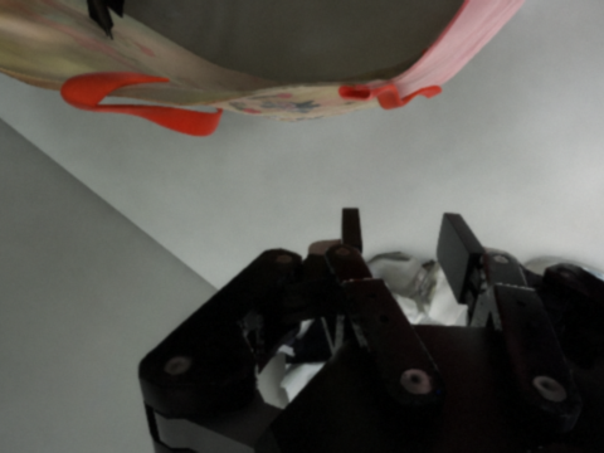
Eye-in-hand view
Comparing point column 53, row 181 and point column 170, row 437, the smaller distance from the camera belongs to point column 170, row 437.
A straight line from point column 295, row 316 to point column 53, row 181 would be 58.4 centimetres long.
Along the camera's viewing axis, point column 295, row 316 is 12.4 centimetres out.
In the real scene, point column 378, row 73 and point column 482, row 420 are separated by 38.5 centimetres, point to point.
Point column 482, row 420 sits 7.2 centimetres from the camera.
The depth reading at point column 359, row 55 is 28.1 centimetres.
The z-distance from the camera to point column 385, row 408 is 7.3 centimetres.
